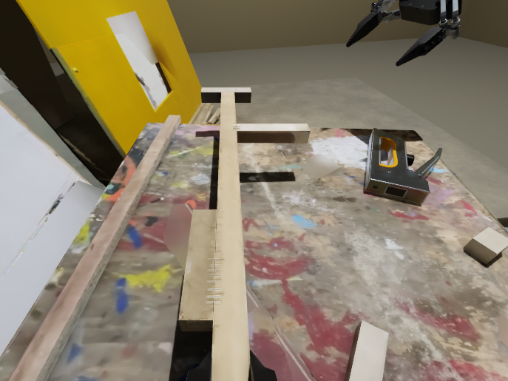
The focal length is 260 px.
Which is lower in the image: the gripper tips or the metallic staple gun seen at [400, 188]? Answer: the gripper tips
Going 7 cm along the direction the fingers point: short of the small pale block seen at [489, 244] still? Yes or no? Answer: yes
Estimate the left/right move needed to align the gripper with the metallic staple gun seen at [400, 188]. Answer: 24.2 cm to the right
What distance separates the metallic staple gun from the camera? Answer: 37.0 cm
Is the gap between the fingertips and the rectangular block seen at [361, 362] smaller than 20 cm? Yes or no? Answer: yes
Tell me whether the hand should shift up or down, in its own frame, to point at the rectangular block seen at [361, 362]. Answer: down
